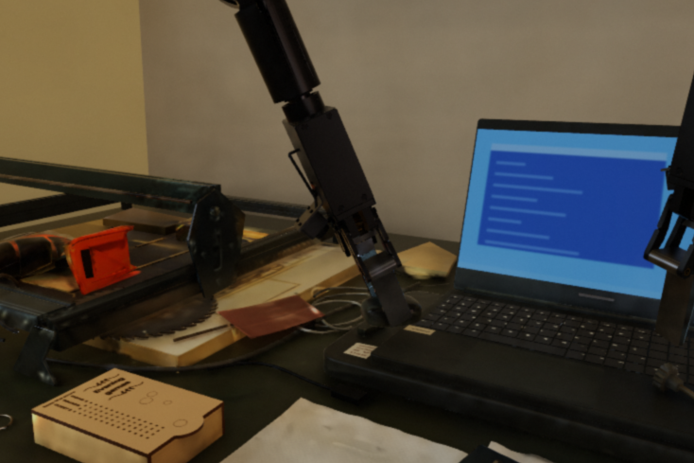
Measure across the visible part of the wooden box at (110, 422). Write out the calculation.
Physical size ≈ 14.1 cm
Opposite edges: (45, 402), (202, 450)
Size in pixels = √((202 - 45)² + (450 - 402)²) = 164 px
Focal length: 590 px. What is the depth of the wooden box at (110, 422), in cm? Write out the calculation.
Depth = focal length · physical size / size in pixels = 590 · 14.1 / 164 = 50.7 cm
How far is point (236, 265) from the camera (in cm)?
79.5
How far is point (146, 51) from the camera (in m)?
1.475
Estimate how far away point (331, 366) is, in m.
0.604
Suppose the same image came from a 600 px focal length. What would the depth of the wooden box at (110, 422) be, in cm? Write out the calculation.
Depth = focal length · physical size / size in pixels = 600 · 14.1 / 164 = 51.6 cm
